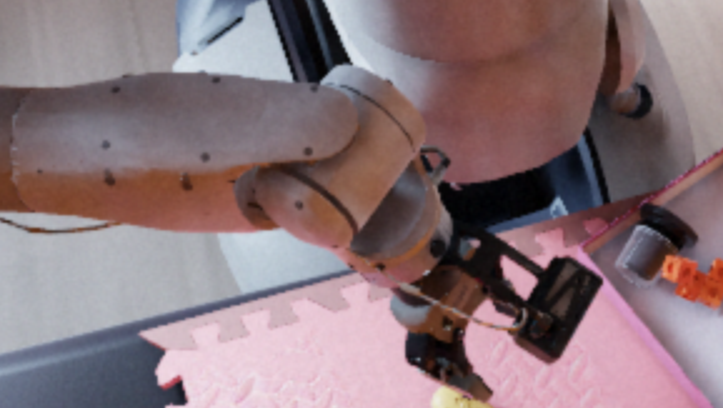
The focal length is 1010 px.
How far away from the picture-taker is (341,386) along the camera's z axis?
2.914 feet

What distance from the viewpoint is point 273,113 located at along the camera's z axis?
603mm

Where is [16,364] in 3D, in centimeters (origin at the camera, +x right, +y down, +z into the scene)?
(-32.2, 15.1, 95.6)

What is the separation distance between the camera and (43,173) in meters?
0.63

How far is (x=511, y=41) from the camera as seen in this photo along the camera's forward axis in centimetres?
75.3

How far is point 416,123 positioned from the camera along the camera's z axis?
2.088ft

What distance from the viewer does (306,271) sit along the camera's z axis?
3.764 feet

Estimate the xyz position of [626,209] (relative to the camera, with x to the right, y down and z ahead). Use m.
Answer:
(0.250, 0.005, 0.938)

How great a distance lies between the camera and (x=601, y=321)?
2.928 feet

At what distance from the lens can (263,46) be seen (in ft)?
4.13

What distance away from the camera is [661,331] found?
881 mm

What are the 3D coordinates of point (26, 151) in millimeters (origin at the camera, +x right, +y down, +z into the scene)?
(-204, -32, 629)

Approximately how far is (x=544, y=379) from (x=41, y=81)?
3.765ft

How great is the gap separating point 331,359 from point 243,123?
13.88 inches
